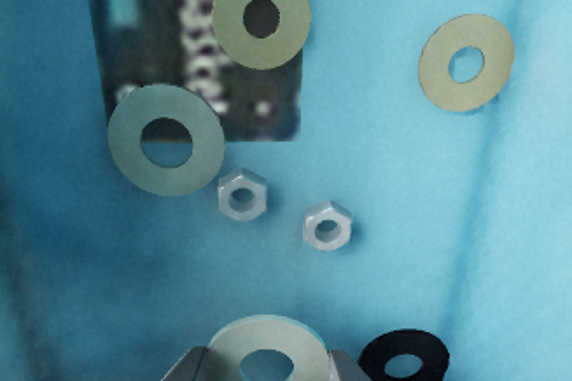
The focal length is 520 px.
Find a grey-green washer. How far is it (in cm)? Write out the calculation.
Location: (191, 105)
Endpoints: (108, 138), (225, 138)
Apparent size = 225 - 108 = 117 px
Actual size: about 2.3 cm
Distance = focal length * actual size / apparent size = 520 * 2.3 / 117 = 10.2 cm
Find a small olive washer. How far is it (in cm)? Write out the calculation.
Location: (258, 53)
Endpoints: (211, 15), (311, 15)
Apparent size = 311 - 211 = 100 px
Actual size: about 1.8 cm
Distance = focal length * actual size / apparent size = 520 * 1.8 / 100 = 9.4 cm
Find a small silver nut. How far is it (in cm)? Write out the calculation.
Location: (259, 200)
Endpoints: (240, 167), (244, 223)
Apparent size = sqrt((244 - 240)^2 + (223 - 167)^2) = 56 px
Actual size: about 1.2 cm
Distance = focal length * actual size / apparent size = 520 * 1.2 / 56 = 11.1 cm
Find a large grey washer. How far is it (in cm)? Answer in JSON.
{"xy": [219, 355], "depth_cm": 10.2}
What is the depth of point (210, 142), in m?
0.104
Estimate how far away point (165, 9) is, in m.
0.093
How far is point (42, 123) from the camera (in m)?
0.104
